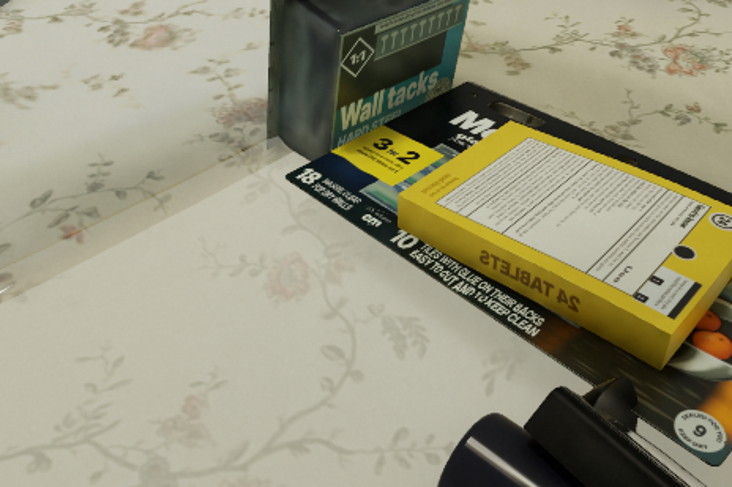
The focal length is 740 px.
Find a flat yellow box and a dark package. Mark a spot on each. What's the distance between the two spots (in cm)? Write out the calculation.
Flat yellow box: at (628, 240), depth: about 26.6 cm
Dark package: at (404, 30), depth: about 34.8 cm
Difference across the image: about 11.5 cm
Depth difference = 34.8 - 26.6 = 8.2 cm
Total distance = sqrt(difference across the image^2 + depth difference^2) = sqrt(11.5^2 + 8.2^2) = 14.1 cm
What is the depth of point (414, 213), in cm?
29.2
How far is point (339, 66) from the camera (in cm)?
33.1
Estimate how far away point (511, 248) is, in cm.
26.4
